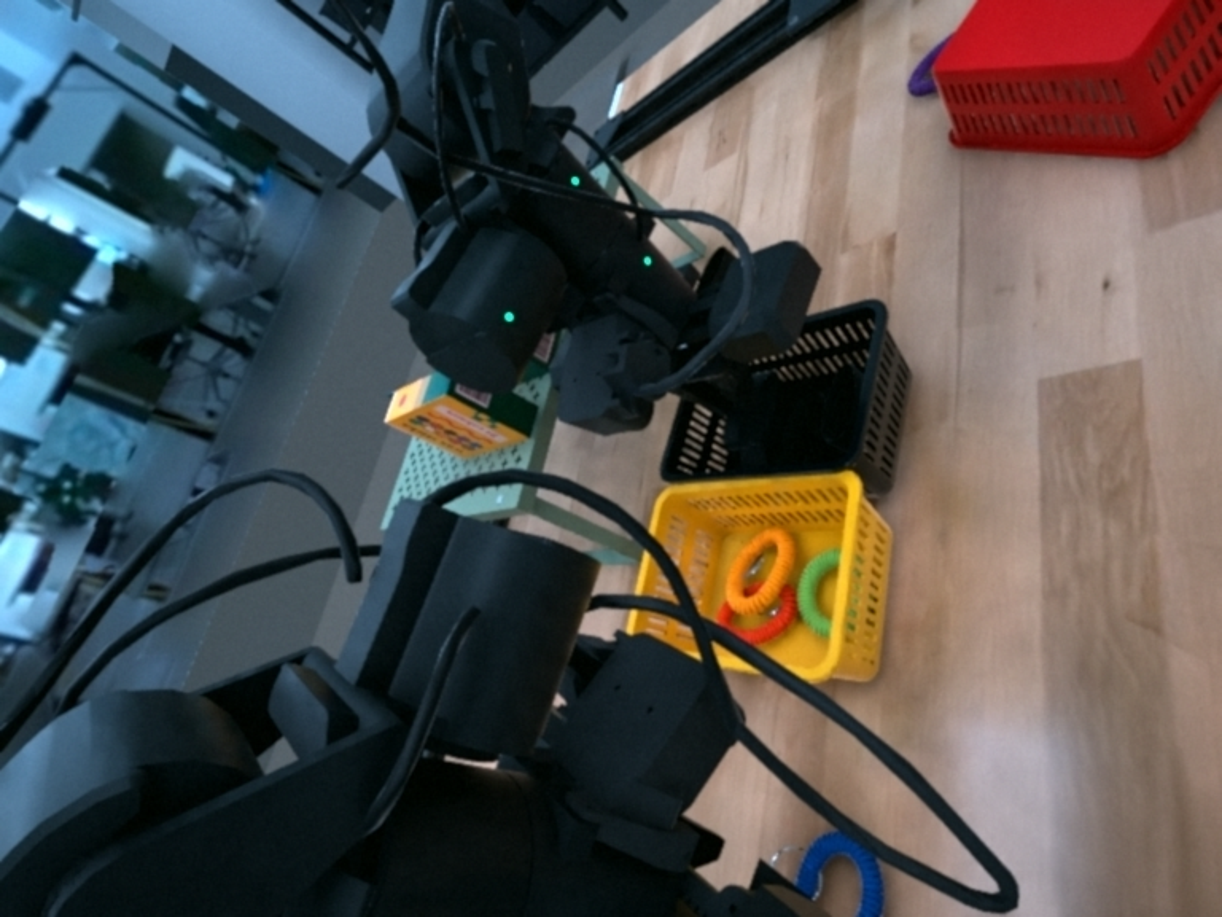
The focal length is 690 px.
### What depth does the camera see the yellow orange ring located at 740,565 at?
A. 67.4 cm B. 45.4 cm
B. 45.4 cm

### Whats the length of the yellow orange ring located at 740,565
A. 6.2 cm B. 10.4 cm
A. 6.2 cm

